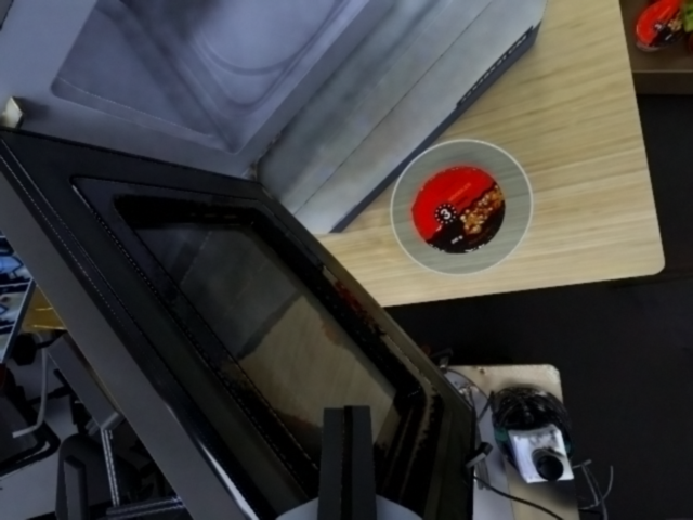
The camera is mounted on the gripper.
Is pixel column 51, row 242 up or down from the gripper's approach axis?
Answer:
up
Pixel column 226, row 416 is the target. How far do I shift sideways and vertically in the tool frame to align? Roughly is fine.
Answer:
left: 5 centimetres, down: 4 centimetres
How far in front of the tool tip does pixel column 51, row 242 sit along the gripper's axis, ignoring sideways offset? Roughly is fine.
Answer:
8 centimetres
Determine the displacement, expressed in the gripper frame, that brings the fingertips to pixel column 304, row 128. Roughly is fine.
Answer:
left: 5 centimetres, up: 7 centimetres, forward: 34 centimetres
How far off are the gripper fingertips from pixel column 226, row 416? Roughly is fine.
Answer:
8 centimetres
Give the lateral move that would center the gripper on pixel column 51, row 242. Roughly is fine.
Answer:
left: 14 centimetres
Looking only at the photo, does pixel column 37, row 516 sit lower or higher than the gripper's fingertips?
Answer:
lower
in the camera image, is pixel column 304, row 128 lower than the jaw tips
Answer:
no
